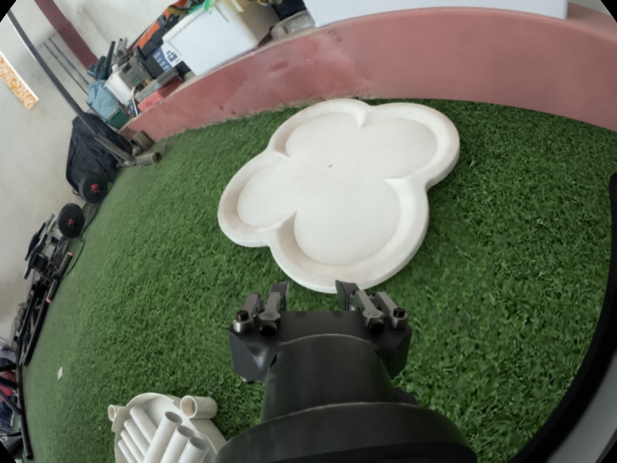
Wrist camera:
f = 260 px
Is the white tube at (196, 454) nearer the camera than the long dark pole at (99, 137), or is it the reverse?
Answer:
white tube
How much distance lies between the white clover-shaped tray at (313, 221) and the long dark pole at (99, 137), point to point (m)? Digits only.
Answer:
1.464
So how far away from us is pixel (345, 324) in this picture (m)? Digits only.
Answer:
0.125
